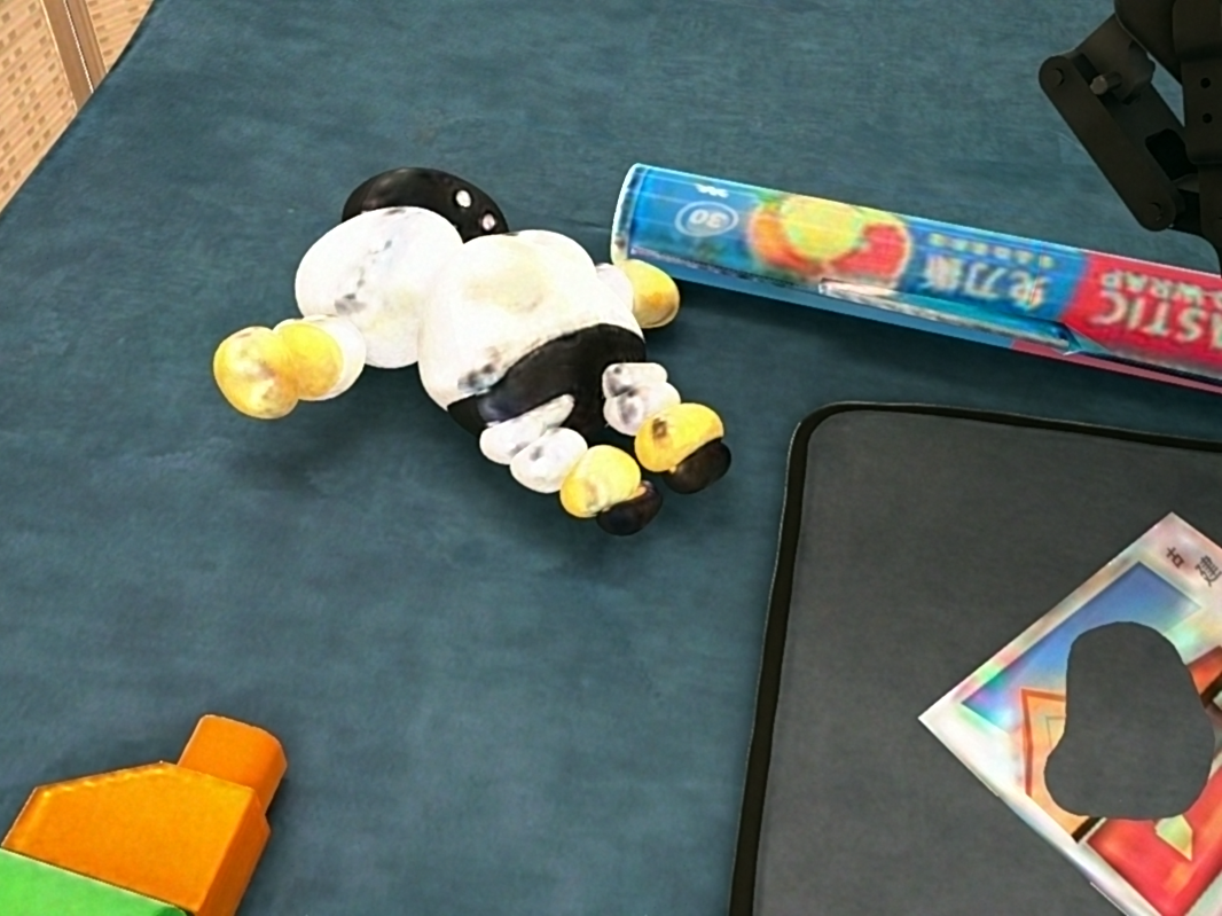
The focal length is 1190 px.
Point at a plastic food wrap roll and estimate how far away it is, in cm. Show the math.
Location: (1009, 298)
Endpoints: (913, 327), (936, 221)
Apparent span = sqrt((936 - 913)^2 + (327 - 221)^2) = 108 px
Actual span: about 4.4 cm
Depth = focal length * actual span / apparent span = 1190 * 4.4 / 108 = 48.5 cm
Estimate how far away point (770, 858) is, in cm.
35.9
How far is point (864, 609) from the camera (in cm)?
41.5
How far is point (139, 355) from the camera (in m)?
0.513
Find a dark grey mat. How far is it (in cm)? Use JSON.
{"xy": [868, 539], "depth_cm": 43.3}
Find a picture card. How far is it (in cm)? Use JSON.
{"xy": [1158, 878], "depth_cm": 35.1}
